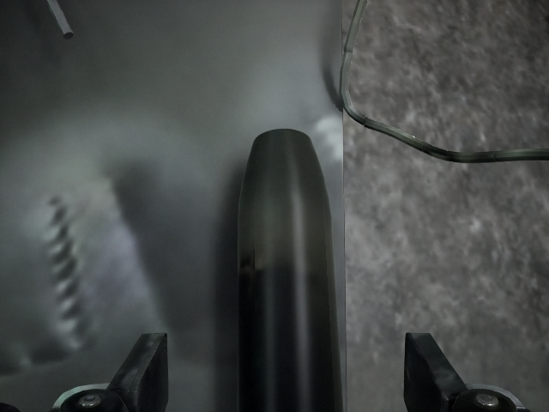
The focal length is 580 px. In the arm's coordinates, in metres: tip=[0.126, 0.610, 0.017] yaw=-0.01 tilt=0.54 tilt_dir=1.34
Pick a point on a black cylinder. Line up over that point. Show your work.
Black cylinder: pixel (273, 240)
Going straight down, the gripper lands at: (270, 365)
Gap right in the picture ~ 0.001 m
Gap up in the picture ~ 0.045 m
Picture right, in the arm's axes = (cos(yaw), sin(yaw)) = (cos(-0.01), sin(-0.01)) = (1.000, -0.010)
Picture up, in the arm's axes = (-sin(yaw), cos(yaw)) = (0.010, 1.000)
Move = gap right * picture right + gap up * picture up = 0.001 * (1.000, -0.010) + 0.045 * (0.010, 1.000) = (0.001, 0.045) m
New position = tip + move = (0.126, 0.610) + (0.001, 0.045) = (0.127, 0.655) m
Distance to move = sqrt(0.001**2 + 0.045**2) = 0.045 m
Already lined up (within 0.02 m)? 0.045 >= 0.02, so no
